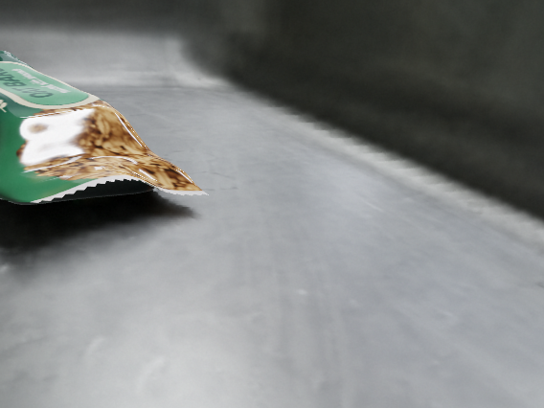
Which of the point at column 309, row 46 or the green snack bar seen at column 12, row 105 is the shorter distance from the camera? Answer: green snack bar seen at column 12, row 105
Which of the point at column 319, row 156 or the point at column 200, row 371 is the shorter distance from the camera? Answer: point at column 200, row 371
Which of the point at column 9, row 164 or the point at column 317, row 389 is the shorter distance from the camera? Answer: point at column 317, row 389
